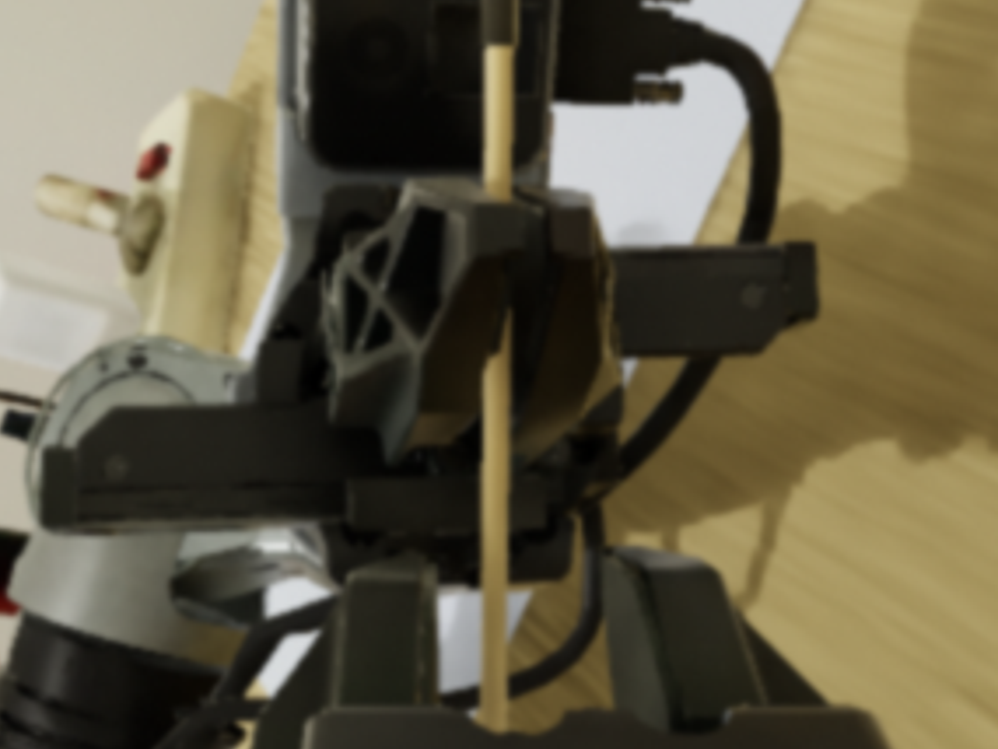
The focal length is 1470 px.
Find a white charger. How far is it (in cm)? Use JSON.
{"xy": [15, 306], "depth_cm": 55.1}
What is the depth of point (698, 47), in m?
0.26
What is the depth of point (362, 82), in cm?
24.1
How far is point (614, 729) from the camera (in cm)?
8.7
